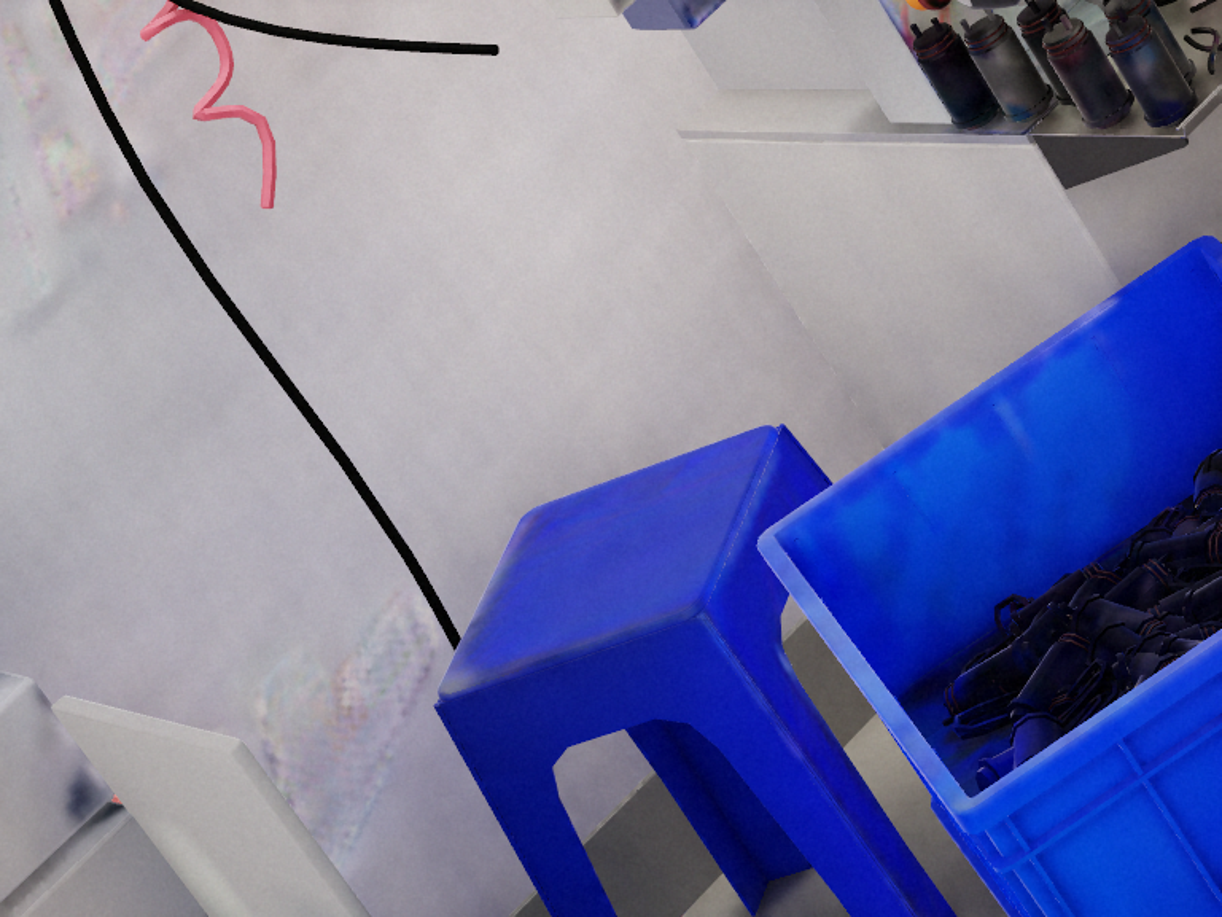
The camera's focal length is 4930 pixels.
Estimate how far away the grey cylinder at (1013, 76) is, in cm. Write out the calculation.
True size ≈ 9.3 cm
Opposite edges: (981, 17), (1036, 117)
Size in the image = √((1036 - 981)² + (117 - 17)²) = 114 px
Depth = focal length × true size / size in the image = 4930 × 9.3 / 114 = 402.2 cm
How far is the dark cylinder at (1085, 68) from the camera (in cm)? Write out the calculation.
True size ≈ 9.3 cm
Opposite edges: (1060, 22), (1116, 124)
Size in the image = √((1116 - 1060)² + (124 - 22)²) = 116 px
Depth = focal length × true size / size in the image = 4930 × 9.3 / 116 = 395.2 cm
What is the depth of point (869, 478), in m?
3.979
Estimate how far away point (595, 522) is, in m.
4.416
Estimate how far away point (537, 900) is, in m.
4.697
